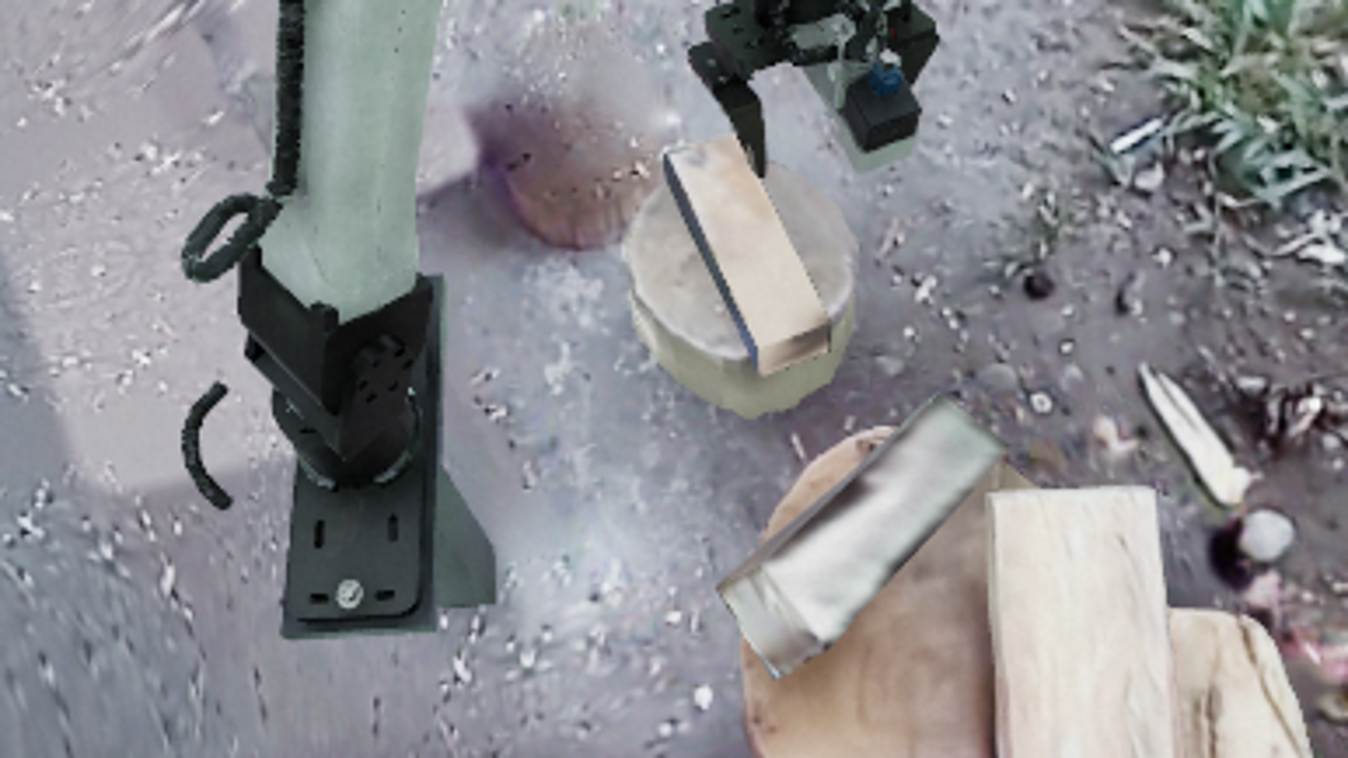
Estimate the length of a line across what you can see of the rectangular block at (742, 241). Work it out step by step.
Real size ≈ 18.1 cm
Edge pixels: (695, 143), (801, 363)
Apparent size = √((801 - 695)² + (363 - 143)²) = 244 px
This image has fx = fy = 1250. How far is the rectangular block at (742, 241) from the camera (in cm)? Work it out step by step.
Distance from the camera = focal length × real size / apparent size = 1250 × 18.1 / 244 = 92.7 cm
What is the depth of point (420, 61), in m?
0.498
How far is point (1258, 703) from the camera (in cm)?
58.2
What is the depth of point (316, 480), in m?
0.668
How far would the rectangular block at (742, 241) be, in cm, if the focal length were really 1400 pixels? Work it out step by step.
Distance from the camera = focal length × real size / apparent size = 1400 × 18.1 / 244 = 103.9 cm
